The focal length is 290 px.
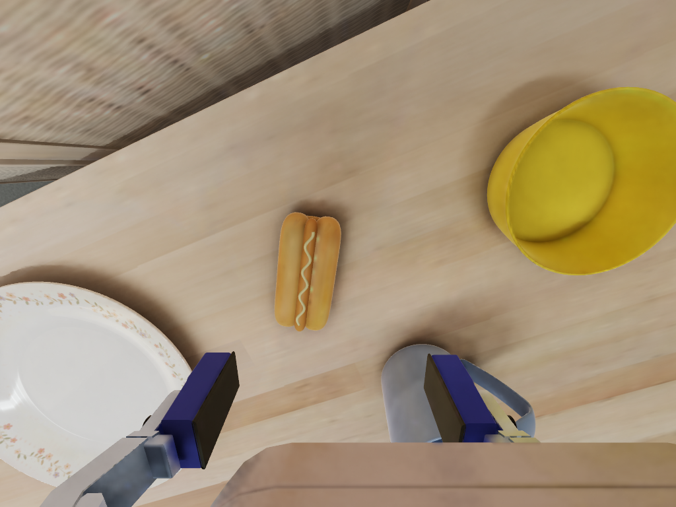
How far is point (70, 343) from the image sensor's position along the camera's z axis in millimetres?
285

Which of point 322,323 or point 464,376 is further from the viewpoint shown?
point 322,323

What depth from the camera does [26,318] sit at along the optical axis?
26.8cm

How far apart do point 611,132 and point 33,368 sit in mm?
563

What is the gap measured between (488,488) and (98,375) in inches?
15.19

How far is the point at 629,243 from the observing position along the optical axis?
20.5cm

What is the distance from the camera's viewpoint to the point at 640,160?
0.206 m

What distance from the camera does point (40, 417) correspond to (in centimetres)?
31.3

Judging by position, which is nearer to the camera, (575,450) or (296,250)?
(575,450)

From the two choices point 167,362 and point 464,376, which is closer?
point 464,376

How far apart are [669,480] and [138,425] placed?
41.6cm

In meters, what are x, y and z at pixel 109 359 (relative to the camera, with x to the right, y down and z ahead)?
(-0.231, 0.108, 0.290)

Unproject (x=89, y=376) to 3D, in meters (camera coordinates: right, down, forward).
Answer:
(-0.258, 0.128, 0.297)

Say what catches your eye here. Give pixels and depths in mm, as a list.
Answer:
- yellow container (542, 183): 229 mm
- toy hot dog (307, 299): 240 mm

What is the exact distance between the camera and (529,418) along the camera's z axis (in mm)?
208

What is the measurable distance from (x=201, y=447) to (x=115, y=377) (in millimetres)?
289

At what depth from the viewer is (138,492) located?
83 mm

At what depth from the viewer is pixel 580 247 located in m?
0.226
